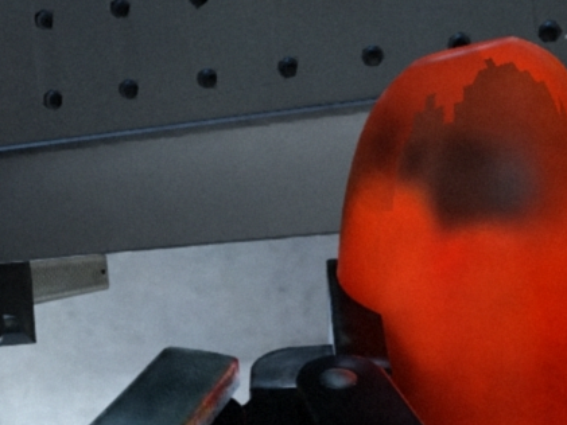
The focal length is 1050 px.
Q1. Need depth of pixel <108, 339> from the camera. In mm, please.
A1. 1096

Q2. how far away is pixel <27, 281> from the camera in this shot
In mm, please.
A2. 437

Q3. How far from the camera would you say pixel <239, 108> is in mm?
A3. 320

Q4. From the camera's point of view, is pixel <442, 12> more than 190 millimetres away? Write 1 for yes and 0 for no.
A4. 1

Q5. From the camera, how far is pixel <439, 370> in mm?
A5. 145

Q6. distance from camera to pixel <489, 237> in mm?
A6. 140

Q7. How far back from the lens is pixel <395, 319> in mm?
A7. 148

